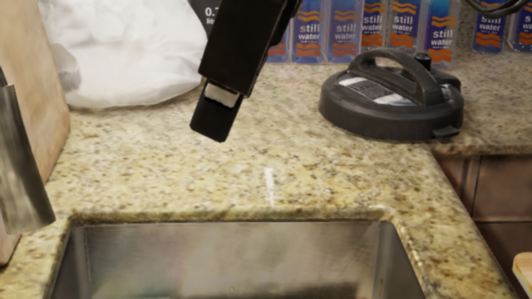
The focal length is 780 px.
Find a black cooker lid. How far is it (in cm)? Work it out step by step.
Pixel: (391, 103)
Opposite edges: (323, 81), (463, 108)
Apparent span = √((463 - 323)² + (108 - 81)²) = 143 px
Real span ≈ 21.6 cm
Distance from the camera = focal length × real span / apparent span = 780 × 21.6 / 143 = 117.8 cm
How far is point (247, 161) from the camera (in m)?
1.064
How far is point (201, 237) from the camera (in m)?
0.967
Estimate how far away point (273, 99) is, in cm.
127.4
